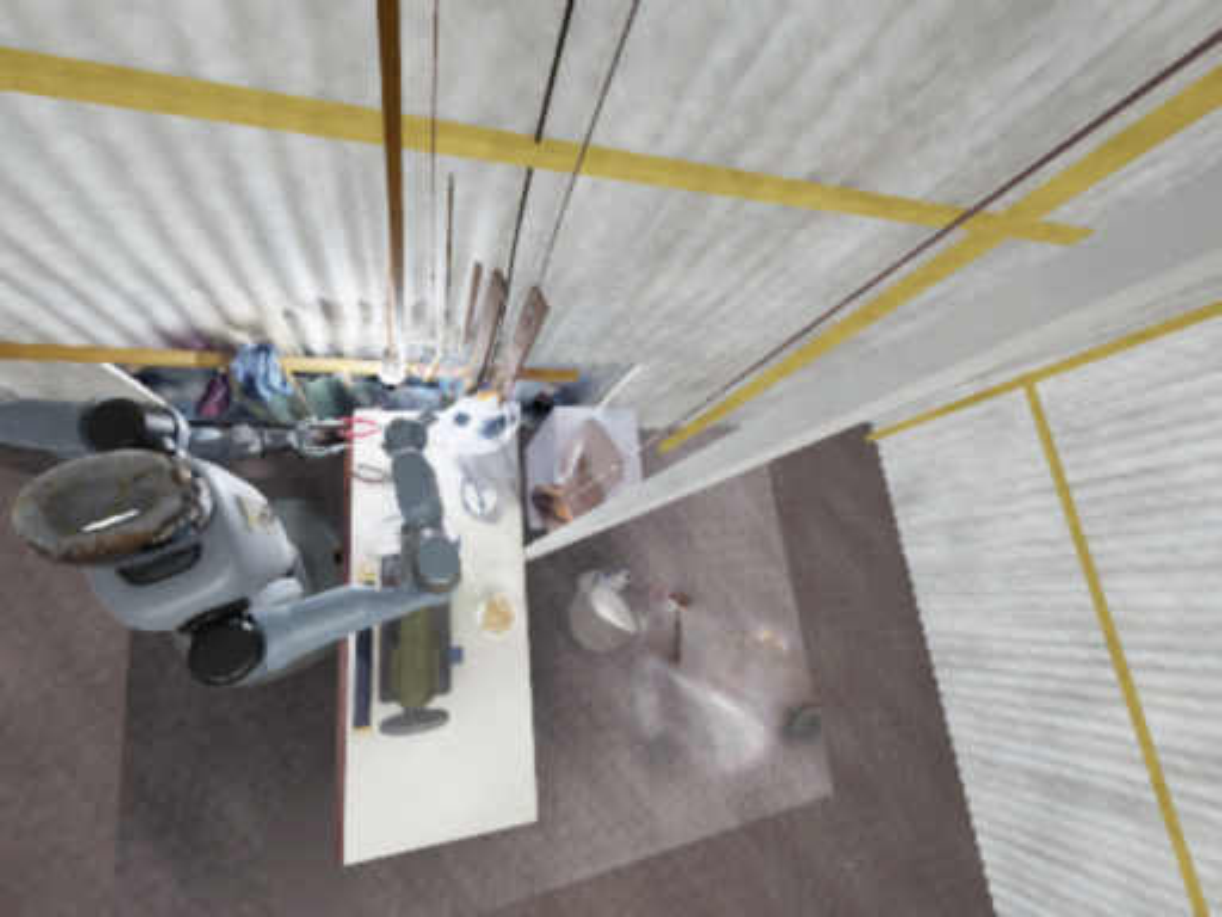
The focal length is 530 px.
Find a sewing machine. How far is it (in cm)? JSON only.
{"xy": [421, 653], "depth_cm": 120.0}
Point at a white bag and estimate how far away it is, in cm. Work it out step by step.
Position in the image: (473, 438)
Endpoints: (475, 399), (480, 453)
Span in pixels = √((480 - 475)² + (453 - 399)²) = 54 px
Real span ≈ 15.0 cm
Distance from the camera = focal length · real span / span in pixels = 530 · 15.0 / 54 = 147.2 cm
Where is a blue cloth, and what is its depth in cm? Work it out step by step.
Position in the image: (258, 385)
Endpoints: (253, 349), (266, 403)
Span in pixels = √((266 - 253)² + (403 - 349)²) = 56 px
Real span ≈ 14.8 cm
Distance from the camera = focal length · real span / span in pixels = 530 · 14.8 / 56 = 140.1 cm
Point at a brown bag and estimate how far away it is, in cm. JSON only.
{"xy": [550, 512], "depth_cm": 160.9}
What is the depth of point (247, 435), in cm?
116.7
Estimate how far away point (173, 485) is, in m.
0.65
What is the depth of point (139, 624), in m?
0.80
